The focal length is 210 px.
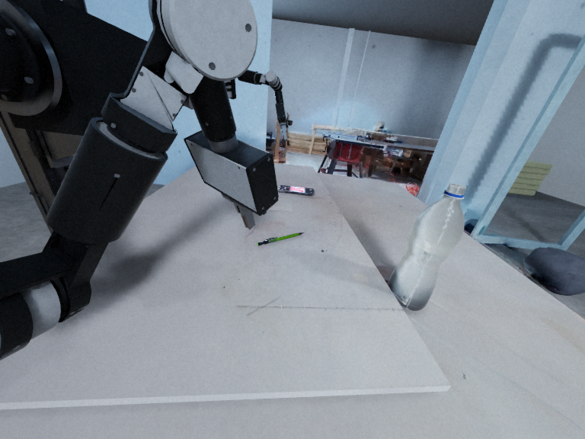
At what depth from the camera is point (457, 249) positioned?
73.1cm

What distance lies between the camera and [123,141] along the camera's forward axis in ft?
0.60

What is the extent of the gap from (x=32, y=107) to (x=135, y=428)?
621 millimetres

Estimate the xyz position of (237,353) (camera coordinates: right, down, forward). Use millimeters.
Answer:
(-83, 200, 314)

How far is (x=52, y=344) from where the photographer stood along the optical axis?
0.976 feet

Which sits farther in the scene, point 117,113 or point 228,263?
point 228,263

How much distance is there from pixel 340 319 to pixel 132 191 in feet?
1.22

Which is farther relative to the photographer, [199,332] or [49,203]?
[49,203]

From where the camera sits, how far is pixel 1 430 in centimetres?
24.0

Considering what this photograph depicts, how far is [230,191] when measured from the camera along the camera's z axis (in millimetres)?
325

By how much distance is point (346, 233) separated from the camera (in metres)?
0.68

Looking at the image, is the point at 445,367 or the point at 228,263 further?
the point at 228,263

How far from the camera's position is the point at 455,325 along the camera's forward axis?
17.38 inches

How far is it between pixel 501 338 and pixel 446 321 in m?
0.10

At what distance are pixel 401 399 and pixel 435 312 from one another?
0.750ft

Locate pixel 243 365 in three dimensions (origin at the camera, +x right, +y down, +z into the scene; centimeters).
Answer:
(-7.0, 20.9, 30.0)

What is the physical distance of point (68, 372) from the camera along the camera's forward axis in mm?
270
